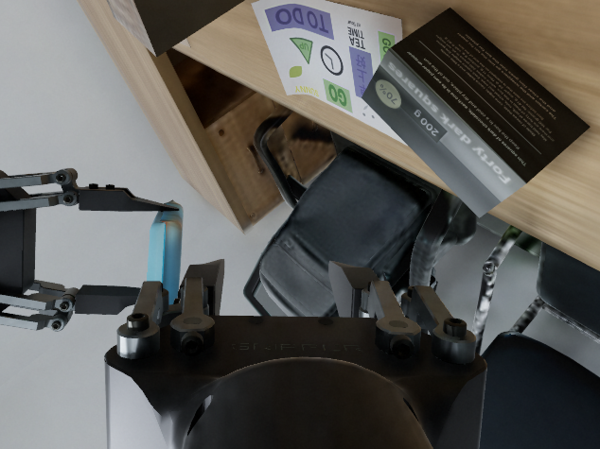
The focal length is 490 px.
Quick check: width of the box @ 491,130?
=> 12.8 centimeters
